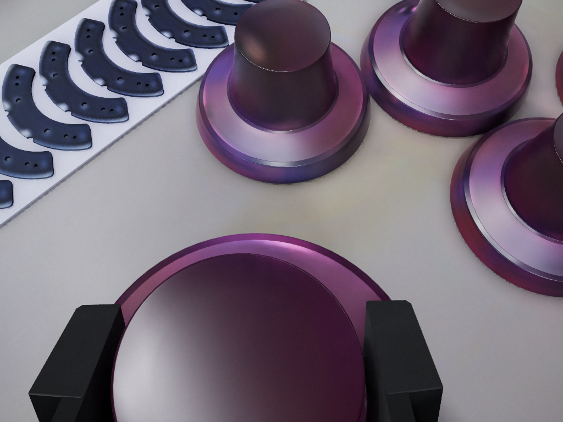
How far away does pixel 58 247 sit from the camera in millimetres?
215

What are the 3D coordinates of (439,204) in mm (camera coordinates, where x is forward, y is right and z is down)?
(221, 65, -3)

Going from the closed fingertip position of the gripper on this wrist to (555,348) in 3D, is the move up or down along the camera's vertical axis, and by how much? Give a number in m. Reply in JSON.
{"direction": "down", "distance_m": 0.028}

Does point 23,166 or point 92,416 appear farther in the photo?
point 23,166

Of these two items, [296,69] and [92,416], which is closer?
[92,416]

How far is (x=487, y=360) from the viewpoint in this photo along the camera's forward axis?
7.69 inches

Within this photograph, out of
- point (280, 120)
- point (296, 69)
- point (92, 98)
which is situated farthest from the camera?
point (92, 98)

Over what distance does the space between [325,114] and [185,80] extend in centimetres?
7.0

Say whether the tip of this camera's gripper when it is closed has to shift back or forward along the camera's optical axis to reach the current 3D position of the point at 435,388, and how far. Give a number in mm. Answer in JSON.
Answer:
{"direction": "back", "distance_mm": 18}

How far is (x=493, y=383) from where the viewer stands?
19.2cm

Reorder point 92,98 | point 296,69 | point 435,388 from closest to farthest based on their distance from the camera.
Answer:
point 435,388 < point 296,69 < point 92,98

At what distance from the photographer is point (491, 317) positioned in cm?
20.2

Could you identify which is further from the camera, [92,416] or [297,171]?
[297,171]

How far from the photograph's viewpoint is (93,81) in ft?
0.808

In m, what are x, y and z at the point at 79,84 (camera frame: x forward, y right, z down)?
(0.246, -0.093, -0.058)

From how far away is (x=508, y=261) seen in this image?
0.201m

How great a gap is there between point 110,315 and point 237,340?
23 millimetres

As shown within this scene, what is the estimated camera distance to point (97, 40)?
25.4 centimetres

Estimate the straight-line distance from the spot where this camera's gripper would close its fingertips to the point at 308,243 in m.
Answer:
0.038

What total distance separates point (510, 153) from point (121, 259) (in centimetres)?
16.1

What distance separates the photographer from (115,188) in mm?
225

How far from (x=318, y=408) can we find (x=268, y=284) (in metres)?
0.019

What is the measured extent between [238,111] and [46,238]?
0.308 ft

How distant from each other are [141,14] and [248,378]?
23.2 centimetres

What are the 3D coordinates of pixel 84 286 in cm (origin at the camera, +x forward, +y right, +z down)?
(20.8, -7.7, 2.9)

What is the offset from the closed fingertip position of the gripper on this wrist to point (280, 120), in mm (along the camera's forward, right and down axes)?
(123, 6, -60)

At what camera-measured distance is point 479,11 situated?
20.3 cm
